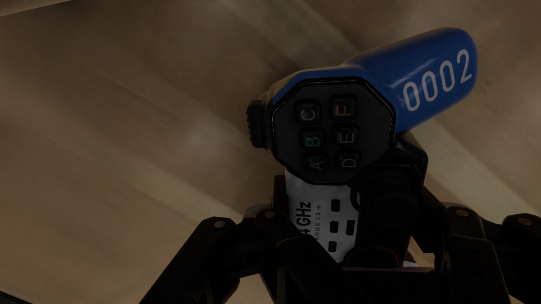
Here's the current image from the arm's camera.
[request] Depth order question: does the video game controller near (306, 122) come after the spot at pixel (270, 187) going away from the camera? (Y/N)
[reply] N
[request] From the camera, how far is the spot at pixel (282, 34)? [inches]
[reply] 6.4
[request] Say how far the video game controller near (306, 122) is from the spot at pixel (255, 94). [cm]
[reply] 7.2
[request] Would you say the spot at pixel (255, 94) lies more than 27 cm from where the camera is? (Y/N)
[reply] N
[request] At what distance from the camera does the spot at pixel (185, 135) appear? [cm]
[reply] 19.0
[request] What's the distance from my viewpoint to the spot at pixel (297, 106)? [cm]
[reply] 11.0
